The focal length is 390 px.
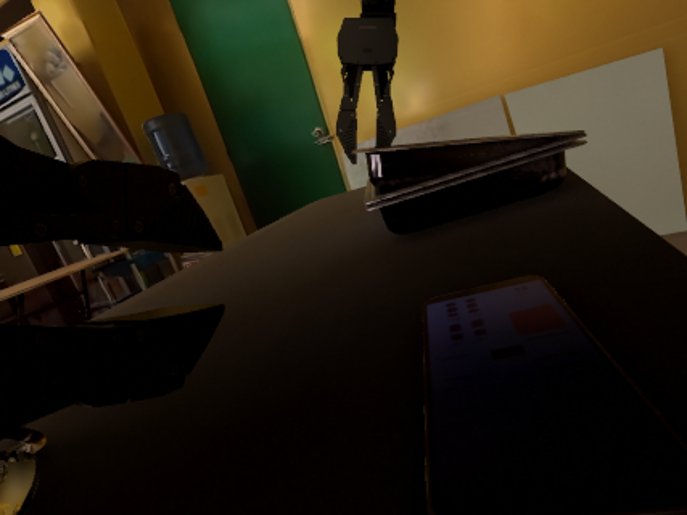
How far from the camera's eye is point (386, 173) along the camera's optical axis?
452mm

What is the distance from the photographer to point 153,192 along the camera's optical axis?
14.5 cm

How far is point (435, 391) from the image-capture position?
0.168m

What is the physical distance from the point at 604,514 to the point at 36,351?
0.146 meters

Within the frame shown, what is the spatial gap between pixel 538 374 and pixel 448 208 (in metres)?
0.324

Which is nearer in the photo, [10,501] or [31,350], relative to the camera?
[31,350]

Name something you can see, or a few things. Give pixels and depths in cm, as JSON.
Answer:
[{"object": "metal pan", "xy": [398, 169], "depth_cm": 45.0}]

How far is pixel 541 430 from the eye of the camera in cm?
13.0

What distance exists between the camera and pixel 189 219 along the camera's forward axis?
0.558 ft

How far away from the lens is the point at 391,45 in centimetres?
50.8

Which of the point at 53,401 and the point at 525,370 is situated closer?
the point at 53,401

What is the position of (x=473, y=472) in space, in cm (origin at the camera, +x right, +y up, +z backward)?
(4.2, -6.9, -12.4)

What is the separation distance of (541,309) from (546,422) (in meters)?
0.083

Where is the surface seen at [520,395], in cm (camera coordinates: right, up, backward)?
(6.9, -5.4, -14.9)

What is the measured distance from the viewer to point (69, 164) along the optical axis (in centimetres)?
11.1

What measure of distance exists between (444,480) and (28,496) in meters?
0.173

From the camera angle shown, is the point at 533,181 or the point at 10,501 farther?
the point at 533,181

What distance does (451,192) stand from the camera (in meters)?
0.452
